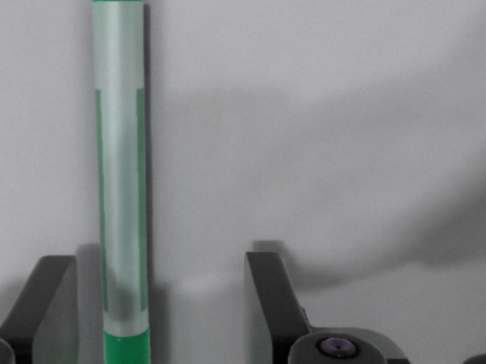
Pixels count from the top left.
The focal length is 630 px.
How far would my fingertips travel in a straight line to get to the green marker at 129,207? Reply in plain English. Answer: Distance from the fingertips to the green marker at 129,207: 2.0 centimeters.
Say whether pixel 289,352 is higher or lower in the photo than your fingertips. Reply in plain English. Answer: Pixel 289,352 is lower in the photo.
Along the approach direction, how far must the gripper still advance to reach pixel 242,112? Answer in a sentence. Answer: To be level with pixel 242,112, the gripper must still advance 1.8 centimeters.
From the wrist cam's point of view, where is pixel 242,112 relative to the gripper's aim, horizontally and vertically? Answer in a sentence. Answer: Depth aside, aligning with pixel 242,112 needs a move of 1.7 centimeters right and 3.5 centimeters up.
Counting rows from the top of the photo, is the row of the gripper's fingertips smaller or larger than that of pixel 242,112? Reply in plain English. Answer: The row number is larger for the gripper's fingertips.
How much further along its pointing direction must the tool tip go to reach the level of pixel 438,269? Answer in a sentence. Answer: The along-axis distance from the fingertips to pixel 438,269 works out to 1.9 centimeters.
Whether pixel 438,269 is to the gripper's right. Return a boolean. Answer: true
